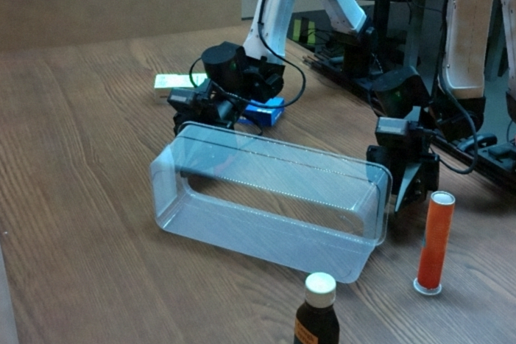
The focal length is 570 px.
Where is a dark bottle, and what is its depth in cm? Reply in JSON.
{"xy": [308, 320], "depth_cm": 56.6}
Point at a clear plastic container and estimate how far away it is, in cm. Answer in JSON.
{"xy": [278, 206], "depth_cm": 69.9}
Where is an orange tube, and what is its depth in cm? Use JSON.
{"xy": [441, 207], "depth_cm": 65.8}
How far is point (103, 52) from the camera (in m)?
1.461
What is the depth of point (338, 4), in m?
1.131
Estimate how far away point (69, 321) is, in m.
0.643
